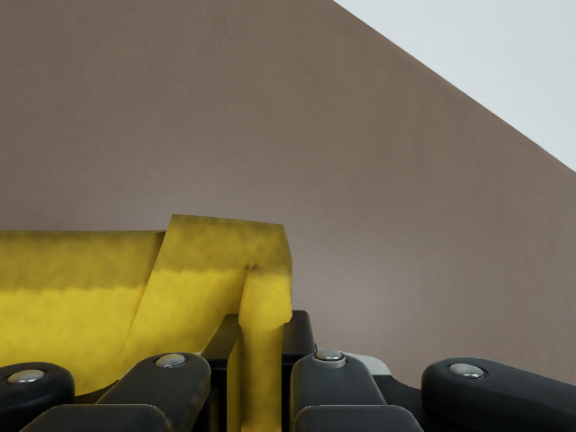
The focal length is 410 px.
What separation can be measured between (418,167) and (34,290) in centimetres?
31.9

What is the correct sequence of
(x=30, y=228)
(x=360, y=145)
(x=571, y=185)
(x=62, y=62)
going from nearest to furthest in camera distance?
(x=30, y=228)
(x=62, y=62)
(x=360, y=145)
(x=571, y=185)

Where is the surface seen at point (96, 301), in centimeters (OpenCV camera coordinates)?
(-4.5, 2.0, 9.8)

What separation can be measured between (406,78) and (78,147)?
0.273 metres

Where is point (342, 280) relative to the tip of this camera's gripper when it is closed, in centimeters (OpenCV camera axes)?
(4.4, 1.0, 18.9)

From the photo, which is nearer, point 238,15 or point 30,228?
point 30,228

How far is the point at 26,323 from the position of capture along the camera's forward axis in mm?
93

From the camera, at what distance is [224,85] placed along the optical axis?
27.8cm

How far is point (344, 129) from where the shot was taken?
1.063 feet

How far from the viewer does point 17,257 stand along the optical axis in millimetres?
95

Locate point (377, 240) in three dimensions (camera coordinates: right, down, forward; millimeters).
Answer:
(69, 19, 319)

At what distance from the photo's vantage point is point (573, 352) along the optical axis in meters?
0.423

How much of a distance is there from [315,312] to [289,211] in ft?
0.233

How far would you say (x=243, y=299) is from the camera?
0.317 feet

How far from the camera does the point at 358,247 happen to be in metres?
0.309

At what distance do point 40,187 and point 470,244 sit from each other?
0.336 m

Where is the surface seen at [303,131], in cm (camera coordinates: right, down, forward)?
(1.2, -6.2, 30.4)

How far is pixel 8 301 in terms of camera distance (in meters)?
0.093

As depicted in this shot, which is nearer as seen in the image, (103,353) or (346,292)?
(103,353)

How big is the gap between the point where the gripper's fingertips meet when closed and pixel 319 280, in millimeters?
181

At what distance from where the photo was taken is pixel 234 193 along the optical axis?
0.266 metres

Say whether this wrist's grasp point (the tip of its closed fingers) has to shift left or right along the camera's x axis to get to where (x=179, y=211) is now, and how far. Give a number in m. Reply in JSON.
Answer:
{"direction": "left", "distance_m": 0.059}

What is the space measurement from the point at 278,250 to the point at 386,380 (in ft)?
0.156

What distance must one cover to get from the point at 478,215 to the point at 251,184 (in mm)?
233

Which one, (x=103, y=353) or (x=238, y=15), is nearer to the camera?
(x=103, y=353)

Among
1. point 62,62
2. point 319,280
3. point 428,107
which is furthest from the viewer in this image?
point 428,107

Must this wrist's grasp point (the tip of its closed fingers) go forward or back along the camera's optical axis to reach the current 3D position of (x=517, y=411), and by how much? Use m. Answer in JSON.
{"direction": "back", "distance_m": 0.060}
